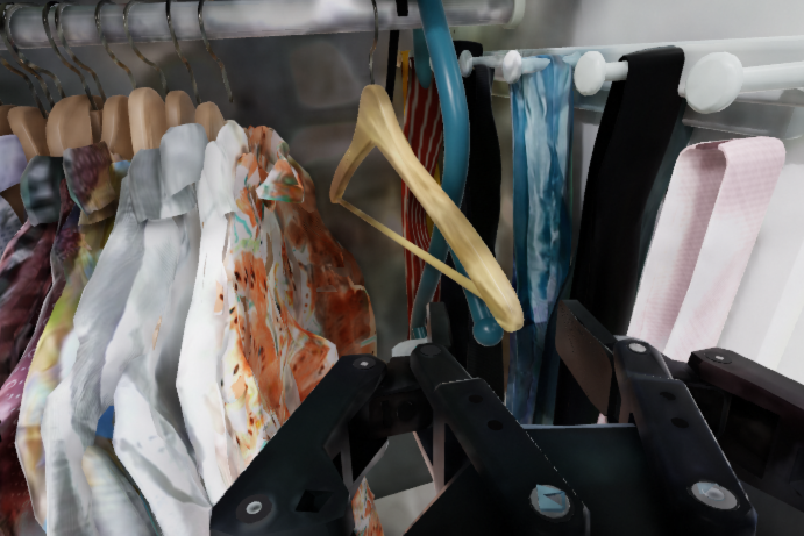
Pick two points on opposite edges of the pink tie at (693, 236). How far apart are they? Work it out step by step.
Real size ≈ 4.1 cm
Edges: (657, 224), (749, 257)
Size in the image = √((749 − 657)² + (257 − 224)²) = 98 px
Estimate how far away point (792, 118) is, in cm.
17.8
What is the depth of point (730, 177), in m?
0.153
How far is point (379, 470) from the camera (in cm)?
97.8
